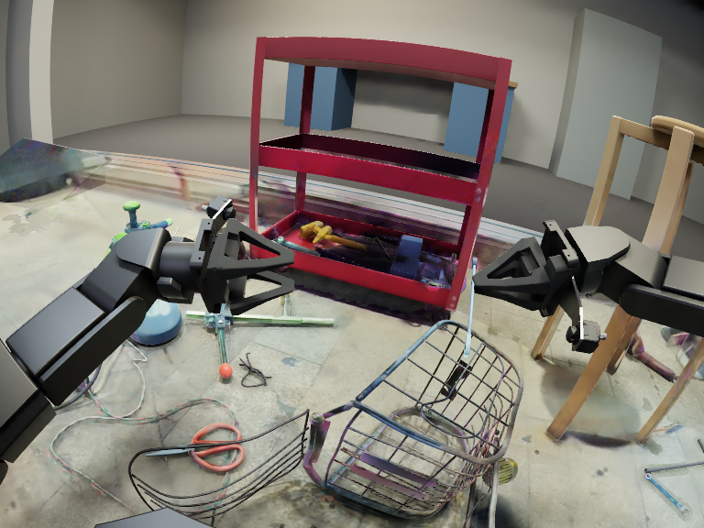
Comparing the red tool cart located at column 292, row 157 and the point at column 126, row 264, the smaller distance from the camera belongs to the point at column 126, row 264.
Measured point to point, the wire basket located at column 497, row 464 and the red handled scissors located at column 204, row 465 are 49.1 cm apart.
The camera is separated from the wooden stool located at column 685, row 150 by 36.9 cm.
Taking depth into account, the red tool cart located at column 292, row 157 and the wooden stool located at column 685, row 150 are 88.7 cm apart.
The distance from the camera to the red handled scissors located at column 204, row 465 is 53.6 cm.
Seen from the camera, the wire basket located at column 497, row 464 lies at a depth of 44.7 cm.
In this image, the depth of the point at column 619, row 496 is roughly 49.9 cm.
